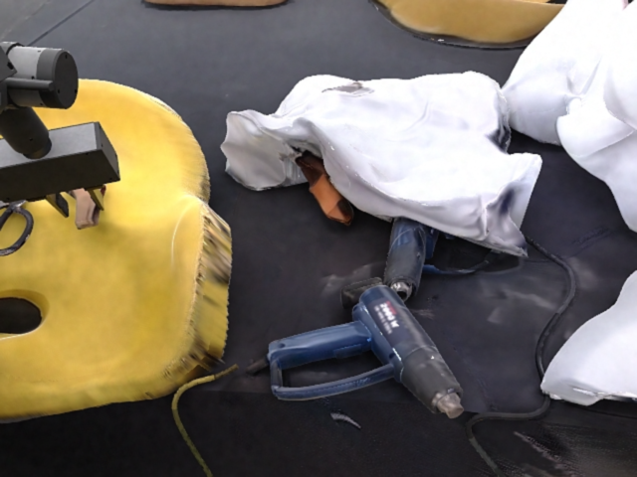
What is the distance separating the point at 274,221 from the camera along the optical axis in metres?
1.079

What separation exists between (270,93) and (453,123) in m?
0.500

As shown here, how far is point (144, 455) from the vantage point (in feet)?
3.032

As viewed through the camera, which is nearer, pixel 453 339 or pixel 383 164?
pixel 453 339

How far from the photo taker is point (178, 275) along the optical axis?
31.78 inches

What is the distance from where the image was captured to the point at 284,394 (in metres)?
0.766

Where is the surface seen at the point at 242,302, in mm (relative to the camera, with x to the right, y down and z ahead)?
(-119, 100, 922)

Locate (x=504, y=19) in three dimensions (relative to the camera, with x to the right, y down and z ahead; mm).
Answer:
(553, -654, 1762)

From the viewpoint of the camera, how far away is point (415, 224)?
3.190ft

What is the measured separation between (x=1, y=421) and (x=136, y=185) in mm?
420

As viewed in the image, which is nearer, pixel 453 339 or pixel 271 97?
pixel 453 339

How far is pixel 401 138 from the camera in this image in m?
1.147

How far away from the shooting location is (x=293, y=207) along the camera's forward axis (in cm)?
111.2

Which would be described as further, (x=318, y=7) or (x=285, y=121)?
(x=318, y=7)

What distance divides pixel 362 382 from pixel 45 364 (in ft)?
1.359

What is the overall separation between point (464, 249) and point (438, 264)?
0.207 ft

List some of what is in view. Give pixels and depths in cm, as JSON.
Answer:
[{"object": "white crumpled cover", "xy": [440, 170], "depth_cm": 106.8}, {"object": "blue heat gun", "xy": [395, 339], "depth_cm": 78.7}]

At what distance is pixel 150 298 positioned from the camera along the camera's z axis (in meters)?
0.831
